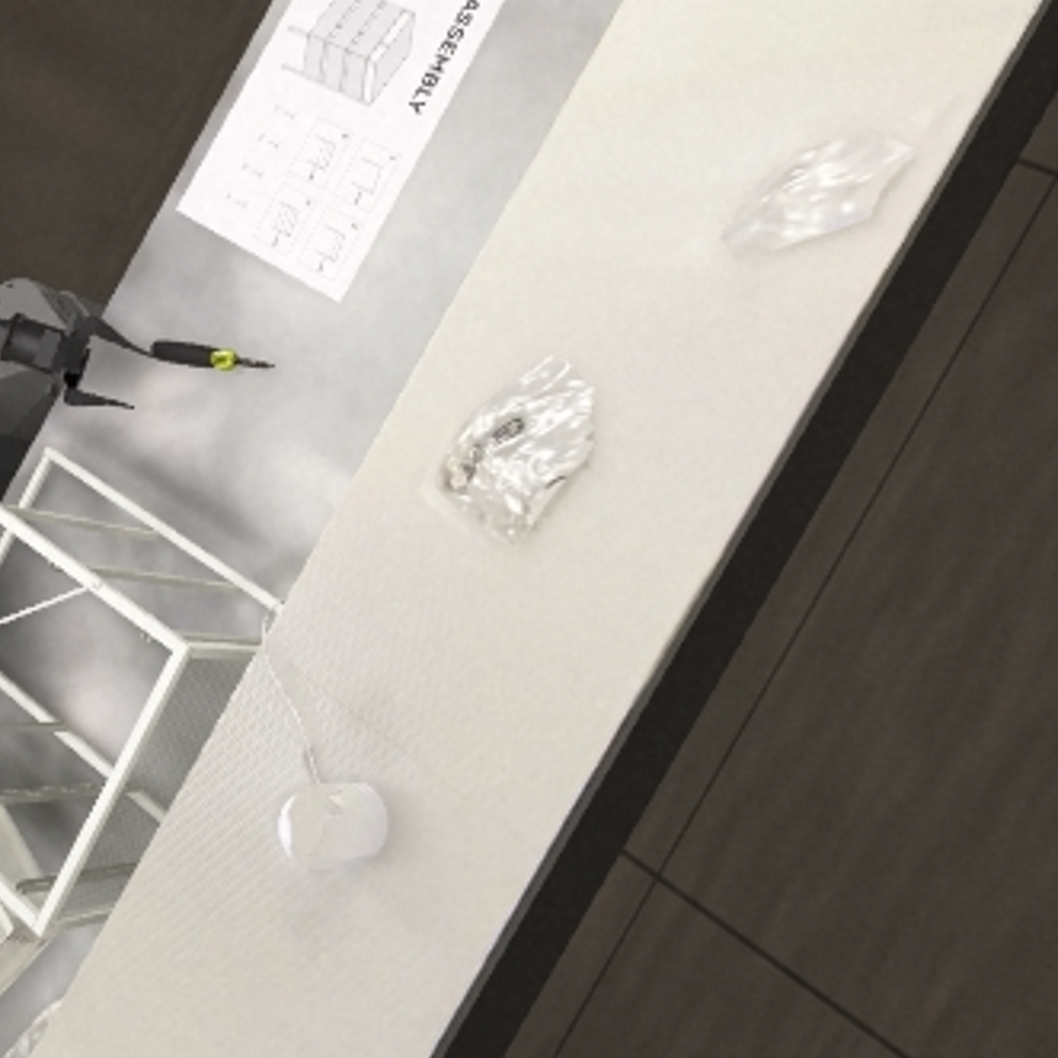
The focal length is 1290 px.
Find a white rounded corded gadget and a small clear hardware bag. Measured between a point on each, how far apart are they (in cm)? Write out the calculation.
White rounded corded gadget: pixel (321, 810), depth ≈ 96.6 cm
Small clear hardware bag: pixel (509, 490), depth ≈ 102.3 cm
Gap in the image plane ≈ 27.7 cm
Depth gap = 102.3 - 96.6 = 5.7 cm
Total distance = sqrt(gap in the image plane^2 + depth gap^2) = sqrt(27.7^2 + 5.7^2) = 28.3 cm
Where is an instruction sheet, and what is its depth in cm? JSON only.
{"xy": [324, 190], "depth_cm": 156.6}
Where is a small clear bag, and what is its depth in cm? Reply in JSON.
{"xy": [851, 167], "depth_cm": 95.6}
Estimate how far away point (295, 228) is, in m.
1.57
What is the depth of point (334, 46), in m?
1.60
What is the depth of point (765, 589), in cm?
192.3
